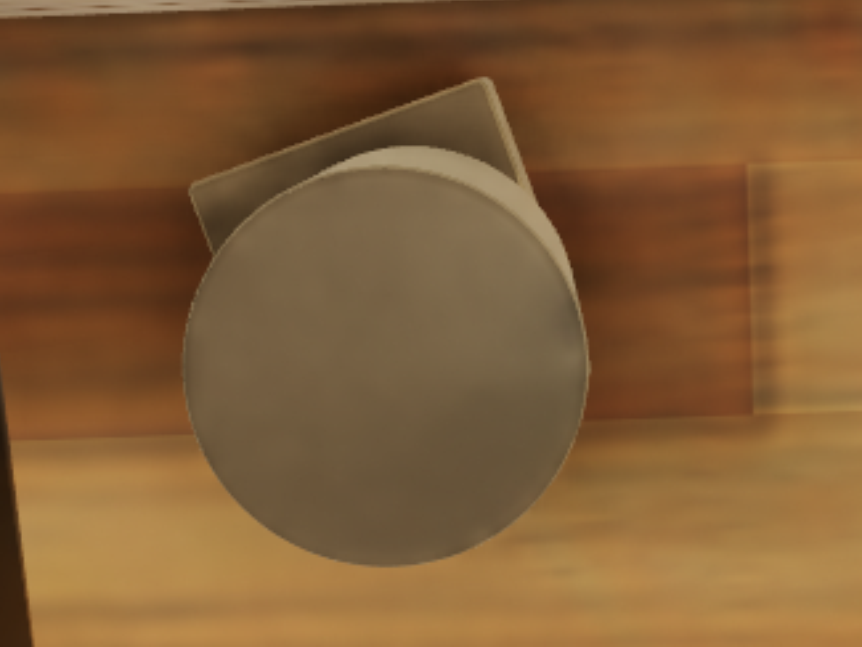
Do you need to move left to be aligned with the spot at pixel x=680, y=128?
No.

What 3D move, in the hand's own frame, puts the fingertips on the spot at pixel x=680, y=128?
1.5cm right, 1.0cm down, 9.4cm forward.

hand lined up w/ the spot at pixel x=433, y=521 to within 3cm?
Yes.

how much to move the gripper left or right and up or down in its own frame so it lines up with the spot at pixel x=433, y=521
0.8cm left, 1.7cm down.

